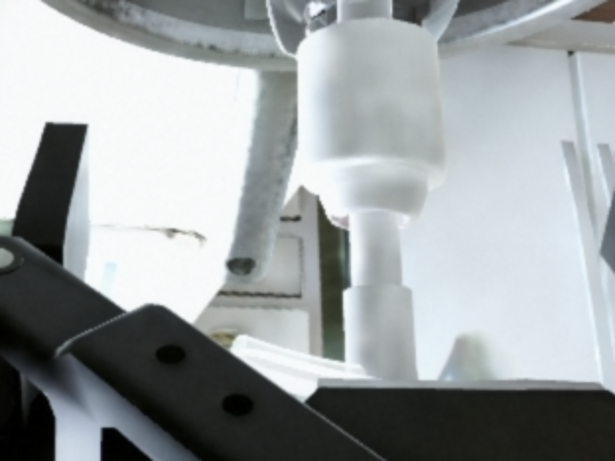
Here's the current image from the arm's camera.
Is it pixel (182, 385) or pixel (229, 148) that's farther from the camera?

pixel (229, 148)

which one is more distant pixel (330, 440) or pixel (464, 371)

pixel (464, 371)

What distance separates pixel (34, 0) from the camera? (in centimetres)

around 40.1 cm

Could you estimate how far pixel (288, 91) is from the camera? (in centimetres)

around 29.6 cm

